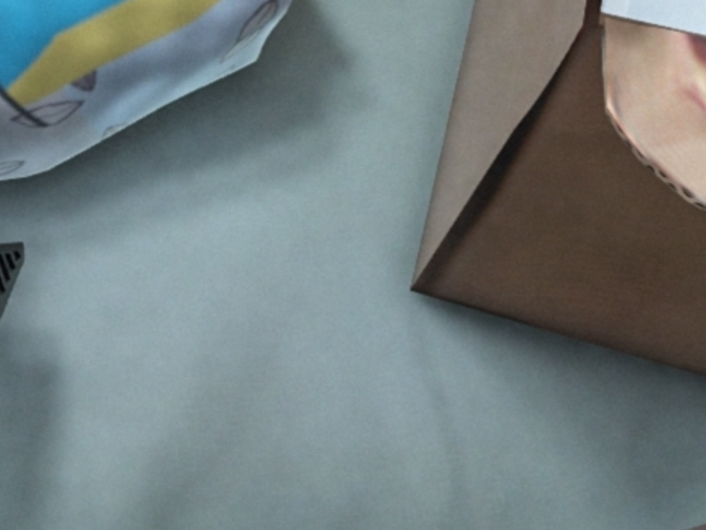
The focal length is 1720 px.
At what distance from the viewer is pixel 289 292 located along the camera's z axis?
17.72 inches

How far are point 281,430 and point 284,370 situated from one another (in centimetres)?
1.6

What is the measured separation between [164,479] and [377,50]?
139 millimetres

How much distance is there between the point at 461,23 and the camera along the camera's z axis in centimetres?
49.3

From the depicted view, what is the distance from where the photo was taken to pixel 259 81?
0.473 m

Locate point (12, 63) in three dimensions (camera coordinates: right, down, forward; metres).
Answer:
(-0.080, -0.047, 0.403)

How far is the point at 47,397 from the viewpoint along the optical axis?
1.401 ft

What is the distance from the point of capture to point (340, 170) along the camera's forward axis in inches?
18.39

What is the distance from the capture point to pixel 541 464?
444mm

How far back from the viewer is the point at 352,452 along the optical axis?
436 mm

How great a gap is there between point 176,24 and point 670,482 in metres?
0.172

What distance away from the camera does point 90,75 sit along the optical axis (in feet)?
1.357

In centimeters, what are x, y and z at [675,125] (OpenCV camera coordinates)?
(5.7, -2.5, 30.7)

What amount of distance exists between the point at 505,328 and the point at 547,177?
3.03 inches

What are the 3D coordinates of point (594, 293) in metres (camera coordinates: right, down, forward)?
(0.060, 0.007, 0.434)

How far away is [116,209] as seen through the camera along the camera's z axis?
0.451 m
